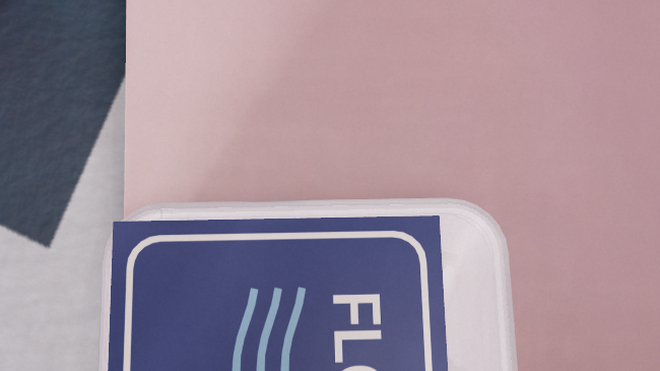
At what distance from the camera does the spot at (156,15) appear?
13.1 centimeters
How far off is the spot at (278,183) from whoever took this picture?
12.5 centimeters
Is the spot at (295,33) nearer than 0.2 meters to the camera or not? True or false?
true
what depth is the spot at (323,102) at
12.8 centimeters
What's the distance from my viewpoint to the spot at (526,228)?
12.5 centimeters
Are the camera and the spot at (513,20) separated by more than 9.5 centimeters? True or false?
true
